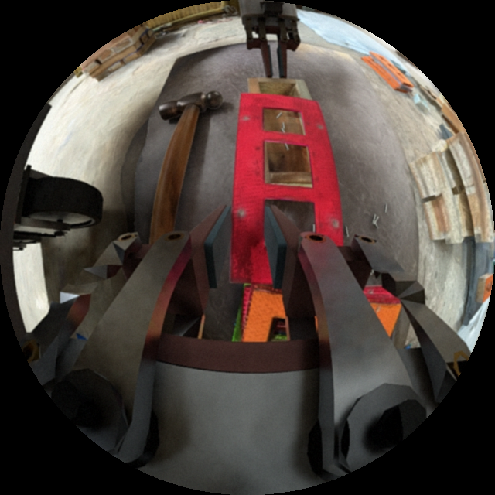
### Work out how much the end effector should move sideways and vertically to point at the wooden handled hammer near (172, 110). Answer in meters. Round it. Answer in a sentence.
The planar move that aligns the end effector with the wooden handled hammer near (172, 110) is 0.11 m to the left and 0.14 m up.

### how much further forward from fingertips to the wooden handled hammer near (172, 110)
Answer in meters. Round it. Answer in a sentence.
Ignoring sideways offset, the wooden handled hammer near (172, 110) is ahead of the fingertips along the gripper's pointing direction by 0.13 m.

